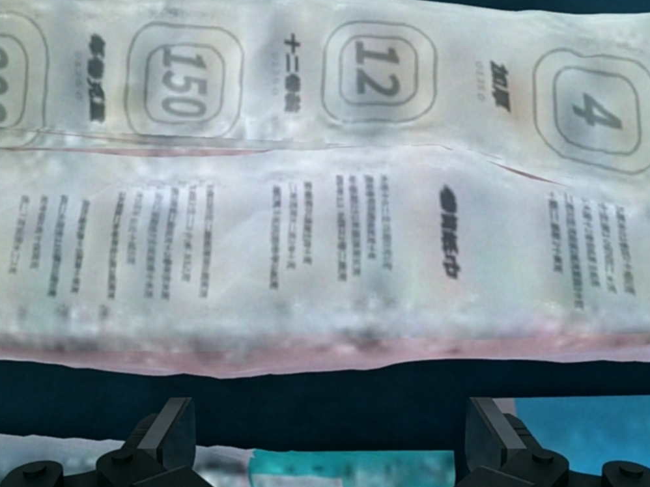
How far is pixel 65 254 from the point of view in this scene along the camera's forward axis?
16.8 centimetres

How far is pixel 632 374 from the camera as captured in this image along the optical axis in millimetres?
237

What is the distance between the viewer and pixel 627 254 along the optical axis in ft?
0.558

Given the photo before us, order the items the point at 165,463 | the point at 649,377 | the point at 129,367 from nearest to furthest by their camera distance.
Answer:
1. the point at 165,463
2. the point at 129,367
3. the point at 649,377

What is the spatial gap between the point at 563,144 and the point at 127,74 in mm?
131

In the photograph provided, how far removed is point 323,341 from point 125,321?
0.176 feet

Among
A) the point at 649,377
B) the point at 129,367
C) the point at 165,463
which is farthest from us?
the point at 649,377

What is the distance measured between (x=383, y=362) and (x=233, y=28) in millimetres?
109

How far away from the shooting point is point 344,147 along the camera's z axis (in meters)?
0.169

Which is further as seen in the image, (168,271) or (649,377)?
(649,377)

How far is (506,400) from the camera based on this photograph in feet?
0.707

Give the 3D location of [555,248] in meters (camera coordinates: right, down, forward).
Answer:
(0.064, 0.001, 0.168)

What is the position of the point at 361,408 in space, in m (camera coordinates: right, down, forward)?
(0.014, 0.064, 0.235)

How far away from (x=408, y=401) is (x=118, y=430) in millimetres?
113

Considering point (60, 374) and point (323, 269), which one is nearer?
point (323, 269)

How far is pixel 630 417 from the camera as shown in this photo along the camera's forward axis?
0.213 m

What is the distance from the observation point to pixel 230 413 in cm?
23.5

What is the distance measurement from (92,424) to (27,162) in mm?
111

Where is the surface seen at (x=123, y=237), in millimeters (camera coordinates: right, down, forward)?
(-56, -2, 167)

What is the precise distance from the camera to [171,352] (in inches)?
6.48

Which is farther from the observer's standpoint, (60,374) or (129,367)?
(60,374)

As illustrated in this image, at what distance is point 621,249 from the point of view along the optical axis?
6.72 inches

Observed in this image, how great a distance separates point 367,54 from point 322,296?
2.83 inches
